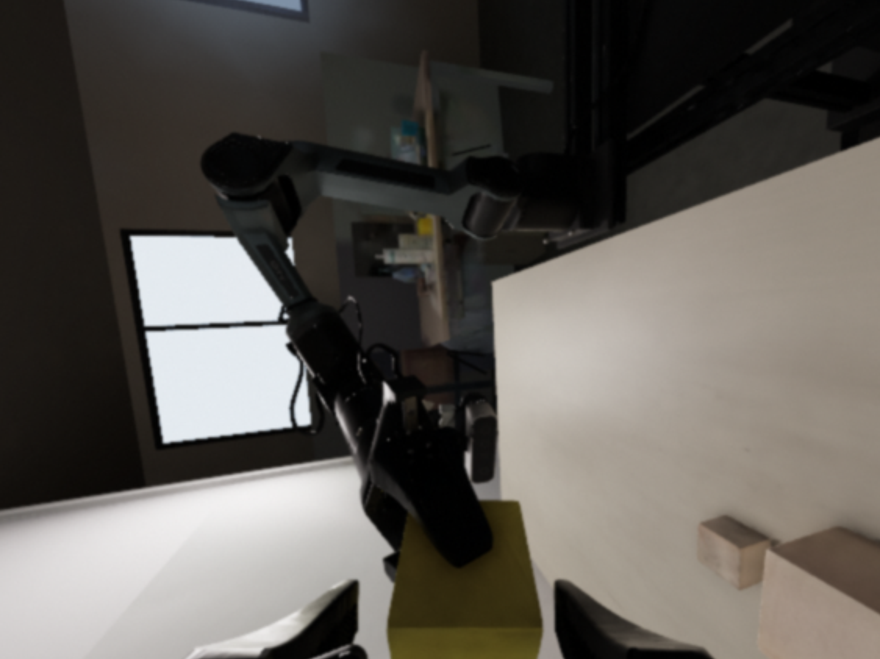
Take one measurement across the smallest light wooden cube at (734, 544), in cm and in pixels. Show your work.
Real size: about 5.4 cm
Endpoints: (718, 575), (745, 525)
Apparent size = sqrt((745 - 718)^2 + (575 - 525)^2) = 57 px
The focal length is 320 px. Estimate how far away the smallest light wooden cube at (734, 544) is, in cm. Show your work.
Distance from the camera = focal length * real size / apparent size = 320 * 5.4 / 57 = 30.3 cm
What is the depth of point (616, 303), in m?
0.449
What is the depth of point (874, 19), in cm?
22.4
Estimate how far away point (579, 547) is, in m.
0.587
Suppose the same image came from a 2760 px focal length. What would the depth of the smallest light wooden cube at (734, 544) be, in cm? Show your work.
Distance from the camera = focal length * real size / apparent size = 2760 * 5.4 / 57 = 261.5 cm
